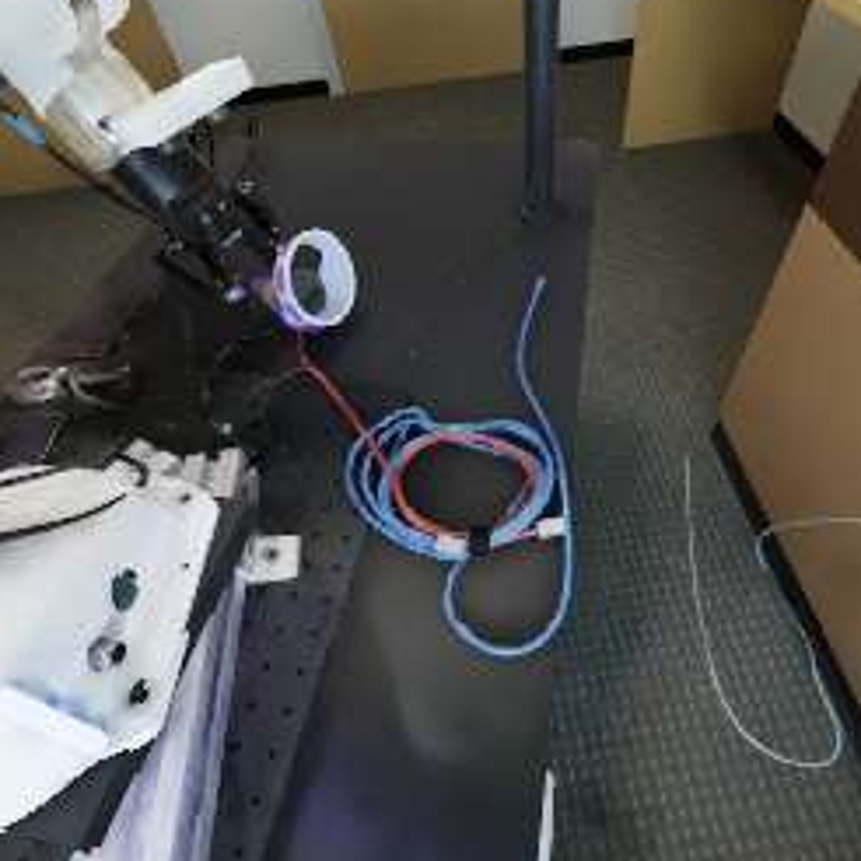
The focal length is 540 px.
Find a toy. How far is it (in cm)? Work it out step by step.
Location: (299, 292)
Edge pixels: (280, 316), (346, 250)
Size in the image = sqrt((346 - 280)**2 + (316 - 250)**2) = 93 px
Actual size ~ 9.7 cm
Depth = focal length * actual size / size in the image = 540 * 9.7 / 93 = 56.3 cm
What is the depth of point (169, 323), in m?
0.621
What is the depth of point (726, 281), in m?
1.632
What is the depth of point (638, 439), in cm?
131.7
